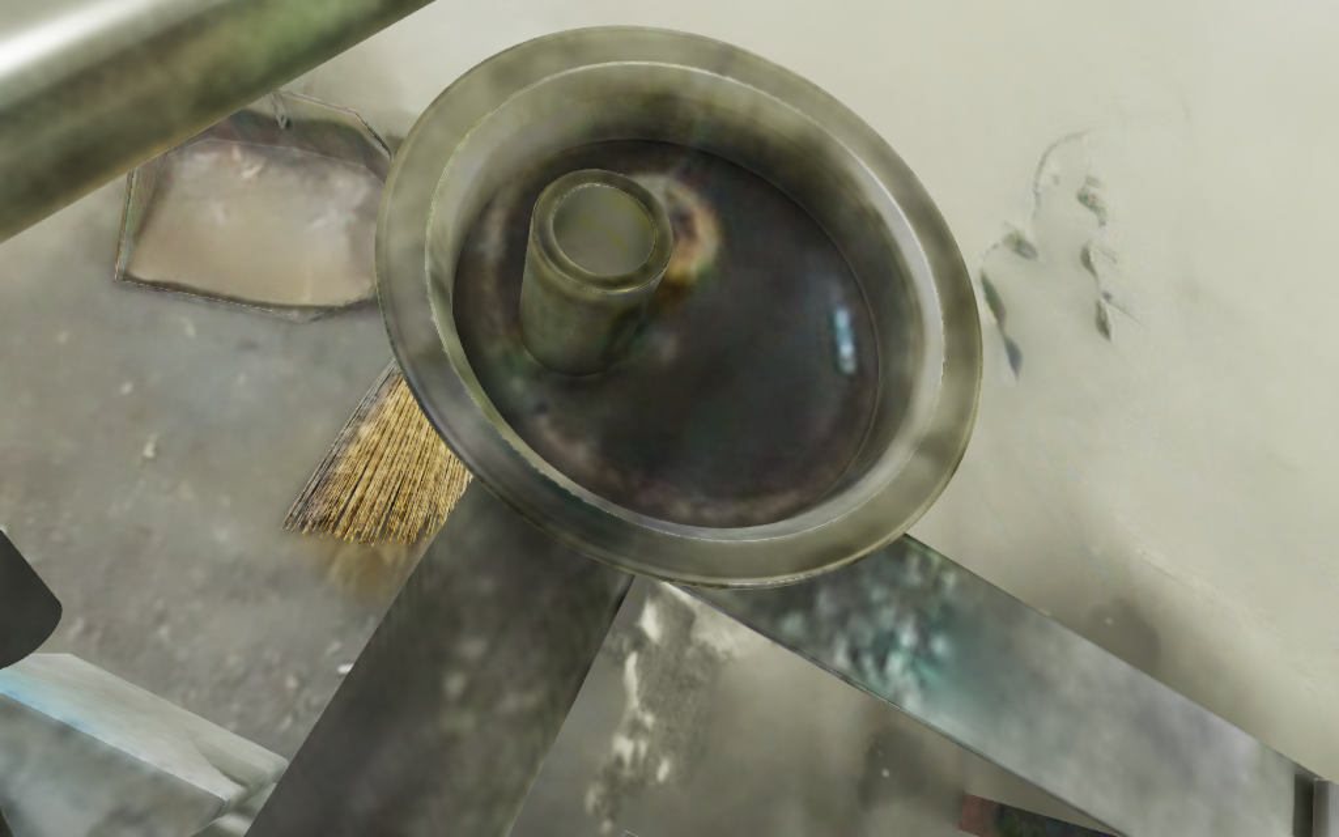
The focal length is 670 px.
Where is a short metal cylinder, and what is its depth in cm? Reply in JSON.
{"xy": [612, 239], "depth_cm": 14.2}
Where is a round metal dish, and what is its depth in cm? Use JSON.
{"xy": [807, 331], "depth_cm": 17.8}
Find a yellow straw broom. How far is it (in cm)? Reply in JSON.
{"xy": [400, 434], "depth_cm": 82.4}
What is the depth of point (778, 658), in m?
0.893
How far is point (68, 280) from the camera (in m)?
0.800
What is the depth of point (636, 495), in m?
0.151
